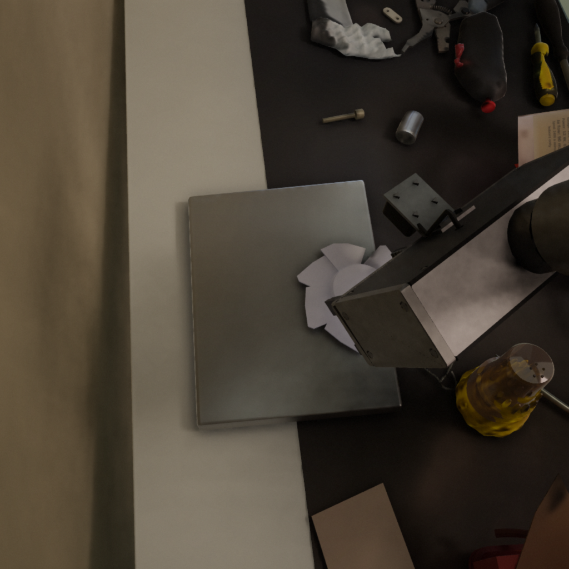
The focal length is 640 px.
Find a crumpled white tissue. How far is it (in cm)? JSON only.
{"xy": [329, 12], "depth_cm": 67.6}
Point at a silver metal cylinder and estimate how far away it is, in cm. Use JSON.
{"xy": [405, 127], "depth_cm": 59.2}
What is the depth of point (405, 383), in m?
0.495
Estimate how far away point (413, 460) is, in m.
0.467
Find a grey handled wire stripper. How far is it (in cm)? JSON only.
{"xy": [464, 10], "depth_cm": 68.4}
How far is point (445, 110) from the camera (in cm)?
63.1
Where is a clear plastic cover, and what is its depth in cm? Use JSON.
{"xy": [508, 374], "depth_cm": 42.0}
